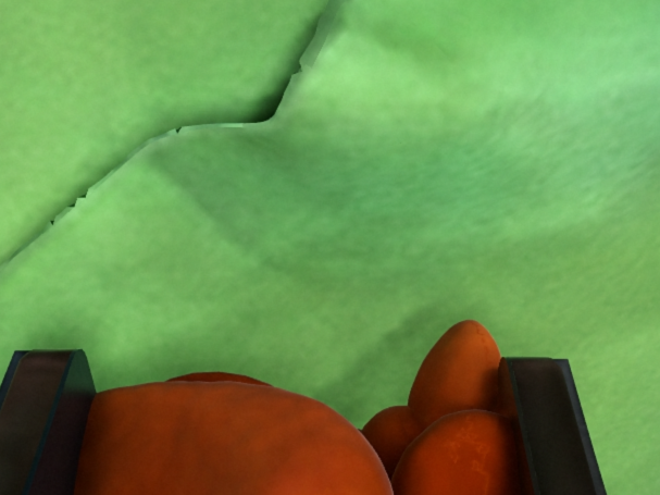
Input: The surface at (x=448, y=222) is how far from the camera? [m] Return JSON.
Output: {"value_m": 0.113}
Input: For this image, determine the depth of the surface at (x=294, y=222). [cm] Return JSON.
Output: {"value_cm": 11.3}
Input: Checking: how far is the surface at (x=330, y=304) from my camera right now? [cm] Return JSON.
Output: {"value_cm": 12.4}
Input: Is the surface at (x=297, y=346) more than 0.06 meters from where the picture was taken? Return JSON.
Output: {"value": true}
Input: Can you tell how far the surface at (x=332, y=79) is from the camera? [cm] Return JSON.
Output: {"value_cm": 9.0}
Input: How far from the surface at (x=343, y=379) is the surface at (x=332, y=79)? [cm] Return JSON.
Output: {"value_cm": 5.7}
